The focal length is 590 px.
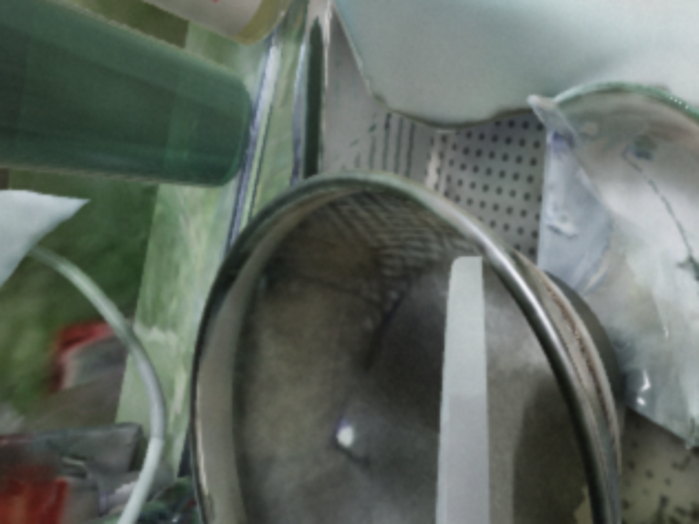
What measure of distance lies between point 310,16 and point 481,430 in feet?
0.714

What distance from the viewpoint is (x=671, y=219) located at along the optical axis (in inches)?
6.76

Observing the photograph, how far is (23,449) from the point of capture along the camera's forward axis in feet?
1.104

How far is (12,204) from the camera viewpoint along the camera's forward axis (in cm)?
23.6

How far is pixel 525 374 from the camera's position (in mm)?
208

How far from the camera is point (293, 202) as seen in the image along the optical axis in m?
0.204

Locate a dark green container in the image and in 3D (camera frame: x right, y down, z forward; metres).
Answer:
(7,85), at (-0.106, -0.060, 0.239)

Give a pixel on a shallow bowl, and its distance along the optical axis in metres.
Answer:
(622, 191), 0.182 metres

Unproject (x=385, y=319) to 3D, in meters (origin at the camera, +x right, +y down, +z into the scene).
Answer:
(0.021, 0.025, 0.263)

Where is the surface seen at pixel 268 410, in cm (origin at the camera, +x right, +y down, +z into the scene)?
(-2.7, 6.2, 27.1)

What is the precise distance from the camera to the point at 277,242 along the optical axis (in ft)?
0.771

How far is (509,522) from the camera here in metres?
0.218

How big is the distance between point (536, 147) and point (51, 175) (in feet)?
0.800

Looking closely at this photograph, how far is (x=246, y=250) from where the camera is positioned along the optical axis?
230 mm
